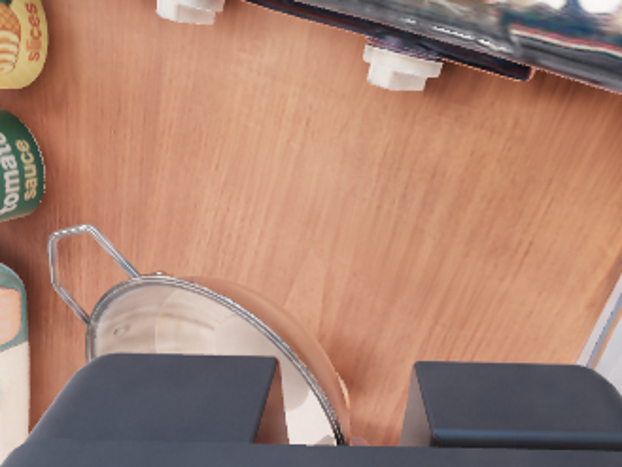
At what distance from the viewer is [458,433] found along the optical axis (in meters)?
0.042

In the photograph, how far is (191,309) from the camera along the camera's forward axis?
7.06 inches

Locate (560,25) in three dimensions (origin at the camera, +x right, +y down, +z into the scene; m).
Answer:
(0.064, -0.053, 0.117)

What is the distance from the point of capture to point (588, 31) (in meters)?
0.115

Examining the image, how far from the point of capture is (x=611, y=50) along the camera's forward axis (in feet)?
0.373

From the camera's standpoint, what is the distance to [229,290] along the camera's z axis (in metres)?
0.141

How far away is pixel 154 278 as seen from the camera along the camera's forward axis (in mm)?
141

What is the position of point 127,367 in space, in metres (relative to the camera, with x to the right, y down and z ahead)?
(-0.017, 0.013, 0.050)

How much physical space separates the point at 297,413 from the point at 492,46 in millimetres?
136

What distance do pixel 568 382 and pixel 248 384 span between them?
3.0 centimetres

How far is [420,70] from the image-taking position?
15.0 cm

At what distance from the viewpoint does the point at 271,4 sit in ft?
0.528

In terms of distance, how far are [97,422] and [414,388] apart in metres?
0.029

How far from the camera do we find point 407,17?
5.35 inches

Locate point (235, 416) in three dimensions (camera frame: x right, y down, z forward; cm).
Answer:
(-0.6, 1.6, 4.4)
